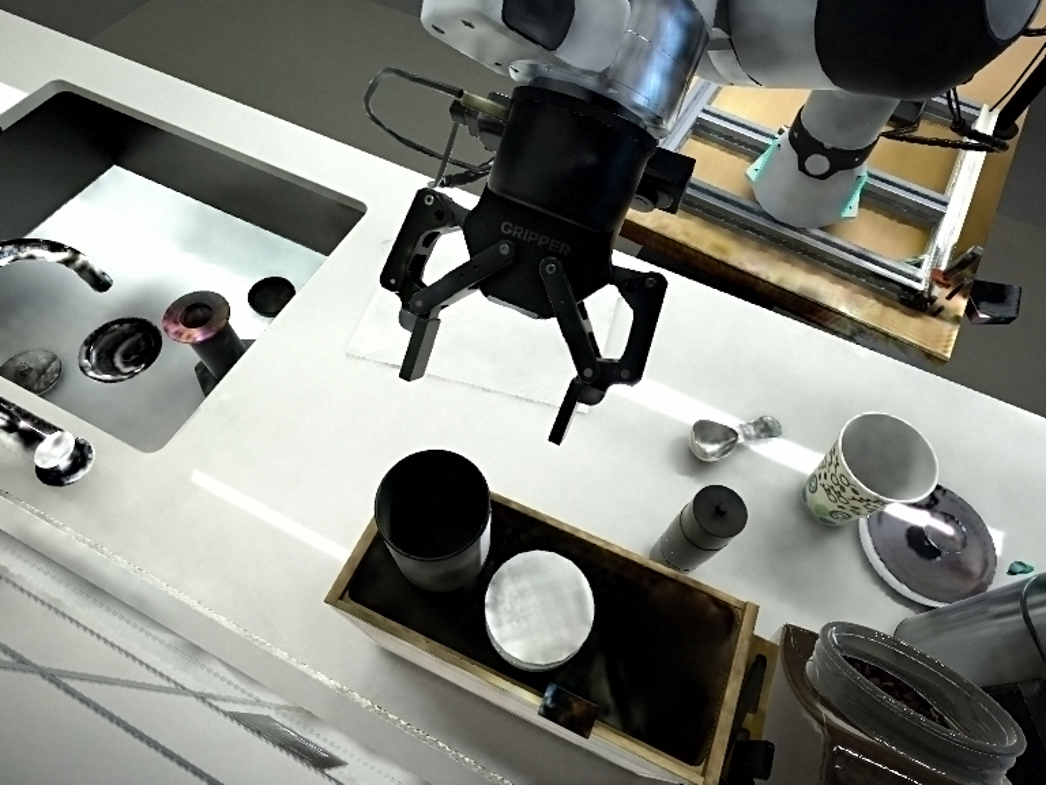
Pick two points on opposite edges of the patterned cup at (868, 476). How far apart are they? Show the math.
Actual size ≈ 8.6 cm
Endpoints: (851, 418), (879, 510)
Size in the image = √((879 − 851)² + (510 − 418)²) = 96 px
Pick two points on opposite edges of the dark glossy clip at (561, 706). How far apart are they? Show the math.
Actual size ≈ 3.2 cm
Endpoints: (543, 697), (593, 722)
Size in the image = √((593 − 543)² + (722 − 697)²) = 56 px
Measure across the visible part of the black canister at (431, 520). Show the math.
Actual size ≈ 6.1 cm
Endpoints: (375, 520), (489, 520)
Size in the image = 489 − 375 = 114 px
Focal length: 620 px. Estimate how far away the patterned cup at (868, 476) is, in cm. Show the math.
Depth = focal length × actual size / size in the image = 620 × 8.6 / 96 = 55.5 cm
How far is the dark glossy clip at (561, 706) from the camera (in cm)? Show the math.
Depth = focal length × actual size / size in the image = 620 × 3.2 / 56 = 35.4 cm
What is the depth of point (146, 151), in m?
0.989
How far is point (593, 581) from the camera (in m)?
0.403
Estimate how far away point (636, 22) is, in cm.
26.3
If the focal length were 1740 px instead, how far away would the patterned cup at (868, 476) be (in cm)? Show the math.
Depth = focal length × actual size / size in the image = 1740 × 8.6 / 96 = 155.9 cm
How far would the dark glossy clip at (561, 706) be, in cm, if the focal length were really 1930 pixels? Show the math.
Depth = focal length × actual size / size in the image = 1930 × 3.2 / 56 = 110.3 cm
